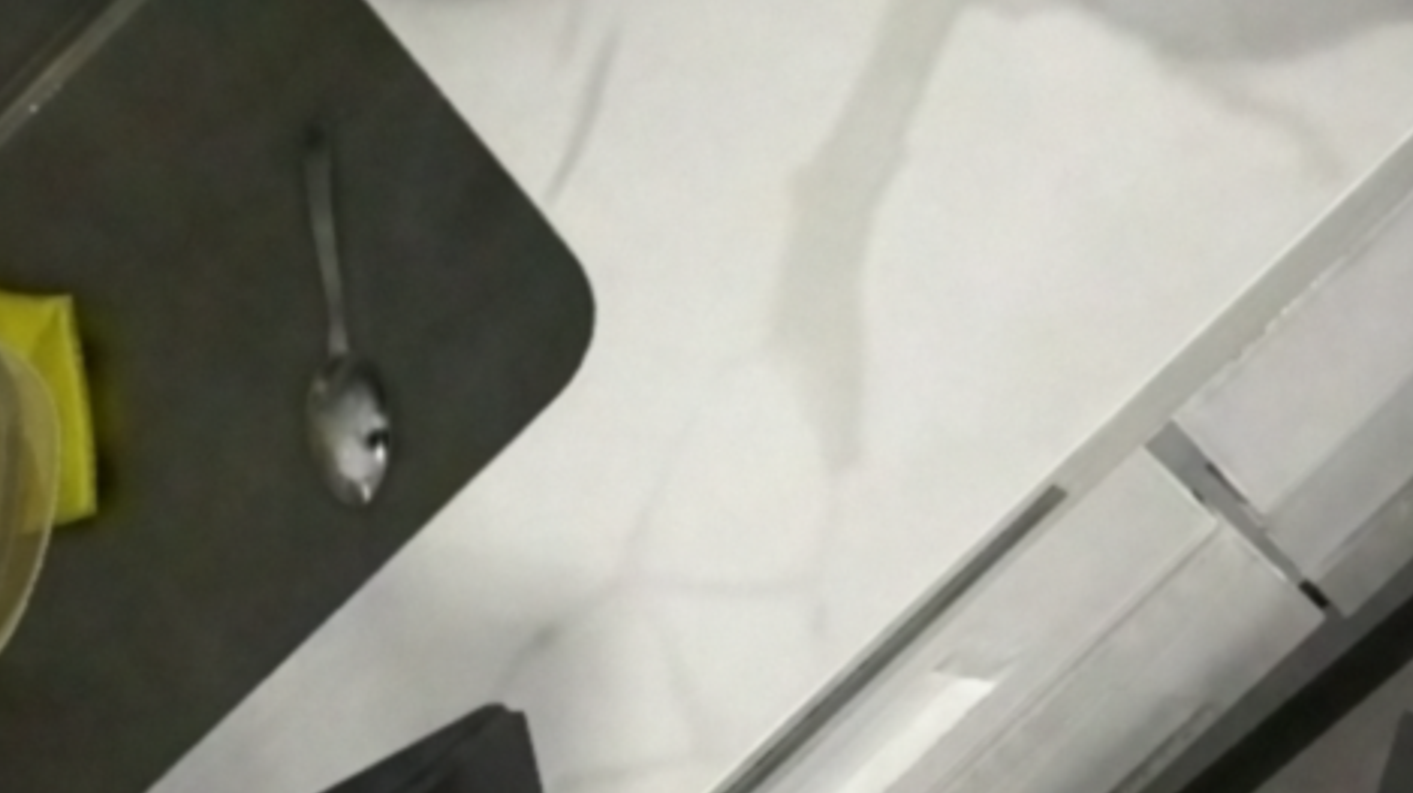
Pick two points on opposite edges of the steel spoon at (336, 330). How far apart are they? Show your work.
Actual span ~ 15.8 cm
Edge pixels: (307, 123), (361, 504)
Span in pixels = sqrt((361 - 307)**2 + (504 - 123)**2) = 385 px
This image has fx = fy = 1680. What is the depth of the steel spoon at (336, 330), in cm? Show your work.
Depth = focal length * actual span / span in pixels = 1680 * 15.8 / 385 = 68.9 cm
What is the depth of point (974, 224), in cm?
33.0
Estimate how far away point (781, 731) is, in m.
0.321
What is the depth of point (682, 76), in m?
0.358
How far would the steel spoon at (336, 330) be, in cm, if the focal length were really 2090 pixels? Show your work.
Depth = focal length * actual span / span in pixels = 2090 * 15.8 / 385 = 85.8 cm
